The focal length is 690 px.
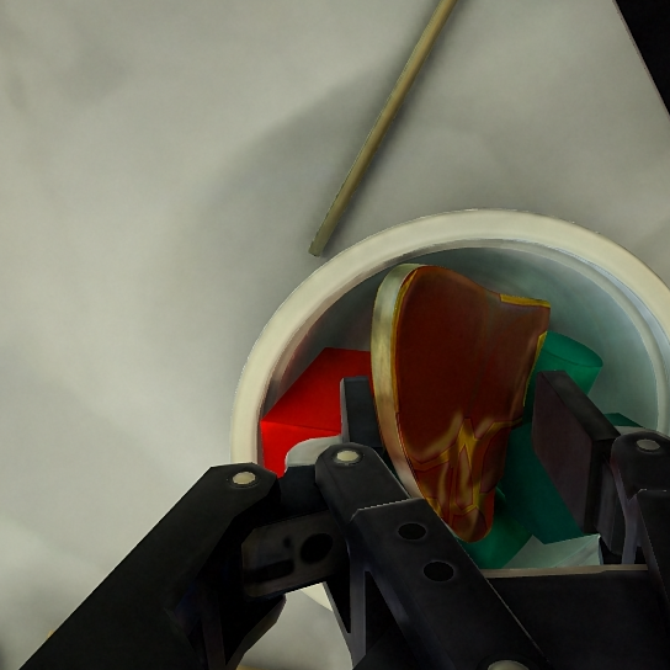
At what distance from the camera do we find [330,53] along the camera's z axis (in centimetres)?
23.6

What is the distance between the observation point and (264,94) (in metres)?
0.24

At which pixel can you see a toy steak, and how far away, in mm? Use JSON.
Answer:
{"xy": [451, 453], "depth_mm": 224}

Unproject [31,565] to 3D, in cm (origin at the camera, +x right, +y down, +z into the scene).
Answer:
(-13.3, 10.1, 30.3)

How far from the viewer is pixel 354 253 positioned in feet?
0.65

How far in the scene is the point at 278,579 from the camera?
120 millimetres

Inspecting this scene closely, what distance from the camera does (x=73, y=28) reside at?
0.757ft

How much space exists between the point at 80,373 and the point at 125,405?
21 mm

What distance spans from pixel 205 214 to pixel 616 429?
0.17m

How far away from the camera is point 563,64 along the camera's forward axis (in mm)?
239

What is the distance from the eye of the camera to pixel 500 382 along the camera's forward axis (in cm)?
23.1

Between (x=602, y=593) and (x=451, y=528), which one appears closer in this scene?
(x=602, y=593)

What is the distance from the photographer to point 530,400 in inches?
9.64

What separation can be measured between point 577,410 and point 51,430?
0.22m

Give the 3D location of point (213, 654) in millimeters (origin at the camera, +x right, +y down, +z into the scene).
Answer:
(-18, 47, 103)

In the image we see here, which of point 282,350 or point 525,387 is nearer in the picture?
point 282,350

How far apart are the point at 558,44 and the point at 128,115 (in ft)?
0.49

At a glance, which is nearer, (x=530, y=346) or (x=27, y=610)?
(x=530, y=346)
